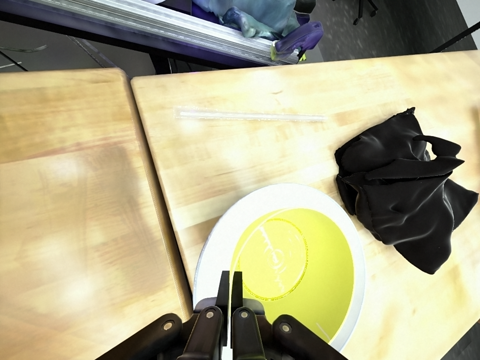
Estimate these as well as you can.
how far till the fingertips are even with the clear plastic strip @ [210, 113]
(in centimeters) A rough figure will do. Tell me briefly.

Still 7cm.

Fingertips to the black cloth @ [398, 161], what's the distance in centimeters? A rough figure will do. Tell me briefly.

Around 27cm, I'd say.

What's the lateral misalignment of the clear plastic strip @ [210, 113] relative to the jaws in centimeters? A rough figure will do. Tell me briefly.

My estimate is 3cm left.

